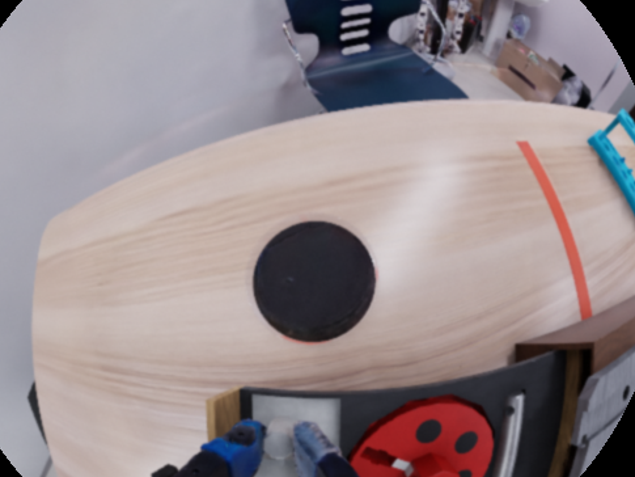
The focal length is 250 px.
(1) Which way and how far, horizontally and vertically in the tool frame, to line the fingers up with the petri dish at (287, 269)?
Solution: Go 0.1 cm left and 3.8 cm up.
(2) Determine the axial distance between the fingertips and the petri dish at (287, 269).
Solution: The petri dish at (287, 269) is 9.4 cm ahead.
